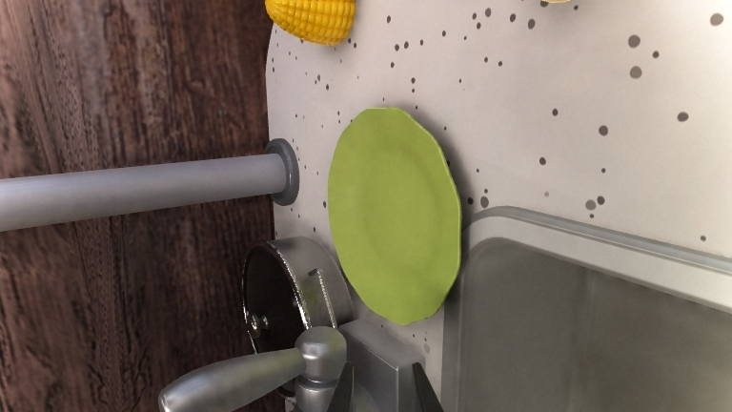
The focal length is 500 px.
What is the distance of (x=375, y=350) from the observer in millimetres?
240

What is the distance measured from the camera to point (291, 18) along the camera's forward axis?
0.765ft

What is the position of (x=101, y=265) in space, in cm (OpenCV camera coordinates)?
(-16.0, 3.6, 30.1)

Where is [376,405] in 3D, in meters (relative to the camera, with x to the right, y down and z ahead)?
(0.005, 0.098, 0.243)

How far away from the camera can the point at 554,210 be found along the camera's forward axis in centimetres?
16.6

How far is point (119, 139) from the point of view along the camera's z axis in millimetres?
294

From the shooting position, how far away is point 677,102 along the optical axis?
0.130 metres

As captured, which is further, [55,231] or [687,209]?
[55,231]

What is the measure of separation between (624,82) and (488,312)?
4.22 inches

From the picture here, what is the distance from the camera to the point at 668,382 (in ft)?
0.684

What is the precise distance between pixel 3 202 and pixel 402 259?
0.633 feet

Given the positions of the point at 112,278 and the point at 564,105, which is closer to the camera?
the point at 564,105

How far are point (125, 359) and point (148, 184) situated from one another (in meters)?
0.123

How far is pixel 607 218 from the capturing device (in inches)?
5.93

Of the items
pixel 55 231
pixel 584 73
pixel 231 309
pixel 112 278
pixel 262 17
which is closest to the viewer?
pixel 584 73

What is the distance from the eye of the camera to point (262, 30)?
330 mm

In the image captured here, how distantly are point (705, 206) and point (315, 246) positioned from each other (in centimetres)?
20.5
